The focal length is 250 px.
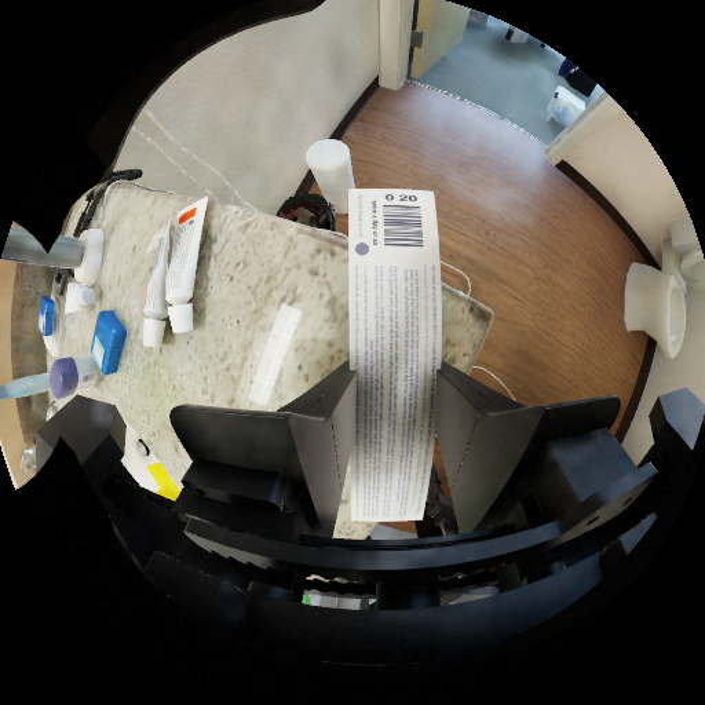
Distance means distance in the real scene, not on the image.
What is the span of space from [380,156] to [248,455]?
126.0 centimetres

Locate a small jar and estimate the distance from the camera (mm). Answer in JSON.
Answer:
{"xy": [90, 373], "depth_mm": 156}

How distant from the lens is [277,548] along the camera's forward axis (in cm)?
2.8

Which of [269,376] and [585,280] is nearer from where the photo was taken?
[269,376]

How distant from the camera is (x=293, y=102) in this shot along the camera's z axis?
1.609 ft

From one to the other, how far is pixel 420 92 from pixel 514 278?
1.164m

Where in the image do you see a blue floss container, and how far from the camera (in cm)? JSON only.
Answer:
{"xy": [110, 324], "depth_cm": 15.0}

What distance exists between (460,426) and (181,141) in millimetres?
630

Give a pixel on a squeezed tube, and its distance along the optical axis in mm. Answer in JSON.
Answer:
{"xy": [179, 271], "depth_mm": 136}

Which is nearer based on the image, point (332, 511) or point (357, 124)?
point (332, 511)

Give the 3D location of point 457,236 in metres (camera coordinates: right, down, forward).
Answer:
(0.445, -0.492, 0.919)

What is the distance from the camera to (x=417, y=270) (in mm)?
85

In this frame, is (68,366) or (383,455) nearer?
(383,455)

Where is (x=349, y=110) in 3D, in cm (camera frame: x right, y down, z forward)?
(-1.6, -113.3, 78.9)

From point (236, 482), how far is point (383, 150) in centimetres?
129.0

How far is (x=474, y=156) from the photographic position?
2.800 ft

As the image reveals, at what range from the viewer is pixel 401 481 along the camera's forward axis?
9.5 centimetres

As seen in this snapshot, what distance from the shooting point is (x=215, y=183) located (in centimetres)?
46.5

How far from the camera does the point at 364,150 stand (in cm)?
89.8

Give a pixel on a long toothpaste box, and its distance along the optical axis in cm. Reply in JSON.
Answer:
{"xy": [386, 225], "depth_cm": 8.4}

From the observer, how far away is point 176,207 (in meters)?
0.148
